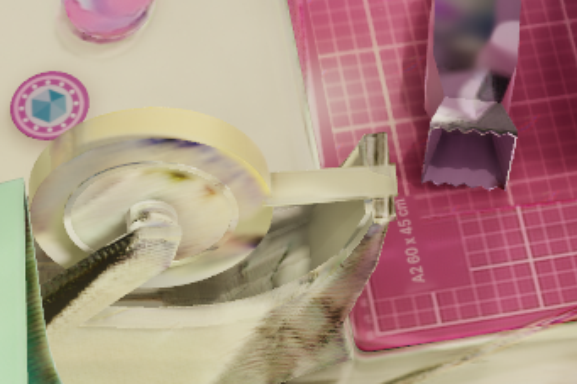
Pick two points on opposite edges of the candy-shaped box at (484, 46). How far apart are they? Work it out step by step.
True size ≈ 4.4 cm
Edges: (428, 44), (517, 48)
Size in the image = √((517 - 428)² + (48 - 44)²) = 89 px
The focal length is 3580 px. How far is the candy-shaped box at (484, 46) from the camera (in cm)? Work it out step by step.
Depth = focal length · true size / size in the image = 3580 · 4.4 / 89 = 177.0 cm
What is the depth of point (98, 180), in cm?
161.1
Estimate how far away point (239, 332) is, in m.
1.658
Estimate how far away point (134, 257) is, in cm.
162.5
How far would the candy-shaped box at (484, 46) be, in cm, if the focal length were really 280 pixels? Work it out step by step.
Depth = focal length · true size / size in the image = 280 · 4.4 / 89 = 13.8 cm
